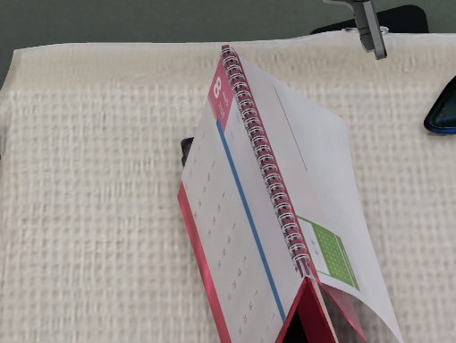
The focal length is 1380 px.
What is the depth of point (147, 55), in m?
1.177
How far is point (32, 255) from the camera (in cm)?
104.4
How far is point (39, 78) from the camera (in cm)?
115.6
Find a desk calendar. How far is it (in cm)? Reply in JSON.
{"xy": [248, 188], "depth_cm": 93.7}
